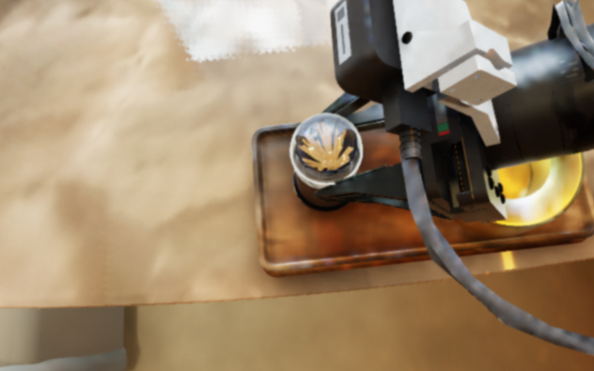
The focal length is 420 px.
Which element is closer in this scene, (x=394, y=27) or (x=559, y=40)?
(x=394, y=27)

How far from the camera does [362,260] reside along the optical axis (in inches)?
11.83

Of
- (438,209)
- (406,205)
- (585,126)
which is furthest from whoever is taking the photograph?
(406,205)

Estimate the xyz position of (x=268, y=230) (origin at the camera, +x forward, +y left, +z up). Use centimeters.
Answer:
(32.2, 2.2, -3.5)

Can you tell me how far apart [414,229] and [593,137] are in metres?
0.148

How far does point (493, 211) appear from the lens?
200 mm

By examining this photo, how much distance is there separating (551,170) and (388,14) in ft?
0.645

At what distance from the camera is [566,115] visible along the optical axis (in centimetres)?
17.5

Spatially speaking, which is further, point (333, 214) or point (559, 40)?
point (333, 214)

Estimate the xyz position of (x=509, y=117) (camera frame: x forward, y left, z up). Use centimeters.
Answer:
(18.5, -9.6, 3.1)

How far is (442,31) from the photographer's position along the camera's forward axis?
0.433 feet

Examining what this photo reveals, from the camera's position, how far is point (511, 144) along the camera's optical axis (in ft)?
0.623

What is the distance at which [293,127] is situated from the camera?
336 millimetres

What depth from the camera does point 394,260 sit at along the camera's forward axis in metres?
0.310

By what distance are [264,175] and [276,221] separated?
0.039m

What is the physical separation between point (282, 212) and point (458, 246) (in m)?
0.133

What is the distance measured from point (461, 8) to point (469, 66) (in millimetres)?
65

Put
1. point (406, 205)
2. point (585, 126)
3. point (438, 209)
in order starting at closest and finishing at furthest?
point (585, 126)
point (438, 209)
point (406, 205)

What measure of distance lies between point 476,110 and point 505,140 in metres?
0.044

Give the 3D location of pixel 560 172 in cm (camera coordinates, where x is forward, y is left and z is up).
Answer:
(27.8, -18.1, 0.9)

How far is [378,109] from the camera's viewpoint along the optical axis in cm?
26.7

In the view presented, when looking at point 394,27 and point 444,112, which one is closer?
point 394,27

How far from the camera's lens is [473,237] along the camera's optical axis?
0.303 meters
